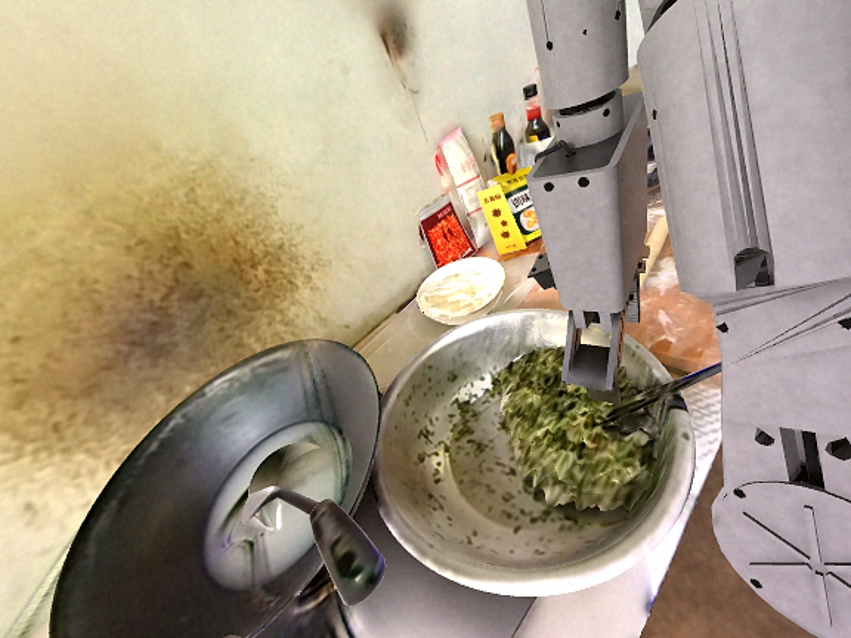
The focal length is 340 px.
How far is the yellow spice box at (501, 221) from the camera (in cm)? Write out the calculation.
Actual size ≈ 14.4 cm
Edges: (489, 187), (512, 250)
Size in pixels = √((512 - 489)² + (250 - 187)²) = 67 px
Distance from the camera = focal length × actual size / size in pixels = 340 × 14.4 / 67 = 73.1 cm
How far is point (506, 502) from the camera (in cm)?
39.3
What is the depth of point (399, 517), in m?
0.33
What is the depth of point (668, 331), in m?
0.48
